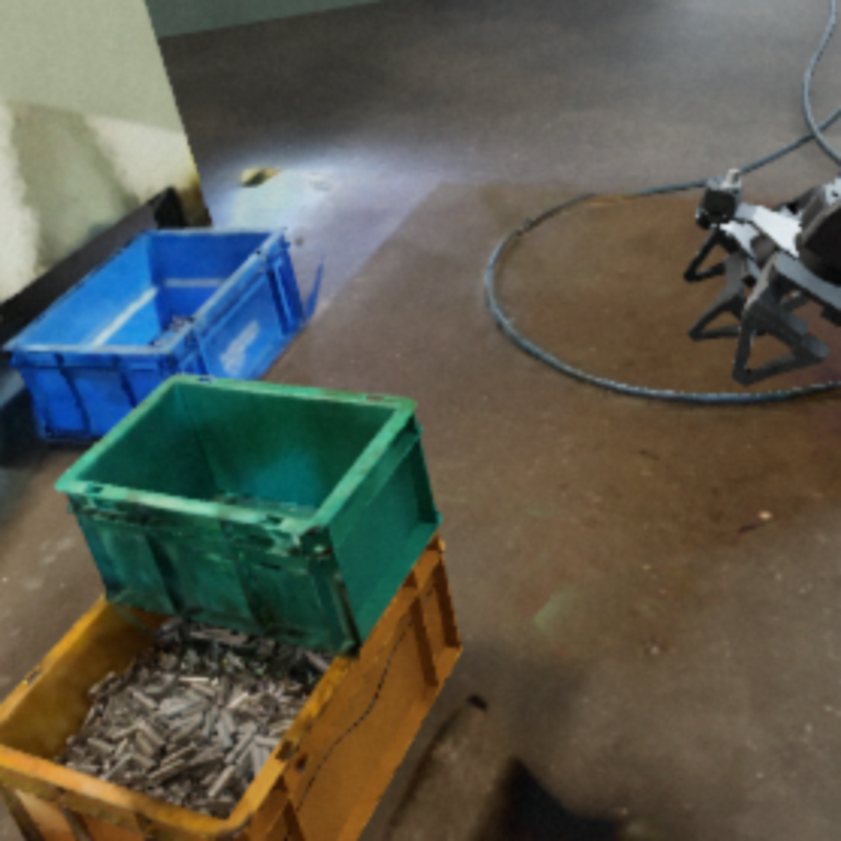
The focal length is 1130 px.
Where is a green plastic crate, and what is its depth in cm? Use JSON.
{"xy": [237, 521], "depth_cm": 98.5}
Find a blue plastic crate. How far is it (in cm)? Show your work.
Location: (89, 388)
Endpoints: (21, 373), (293, 269)
Size in the image = sqrt((293 - 21)^2 + (373 - 269)^2) = 291 px
True size ≈ 48.2 cm
Distance from the camera = focal length * true size / size in the image = 1130 * 48.2 / 291 = 187.2 cm
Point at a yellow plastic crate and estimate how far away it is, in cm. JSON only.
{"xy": [107, 630], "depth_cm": 115.1}
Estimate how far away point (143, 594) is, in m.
1.150
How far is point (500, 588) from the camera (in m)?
1.319
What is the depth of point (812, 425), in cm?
146.7
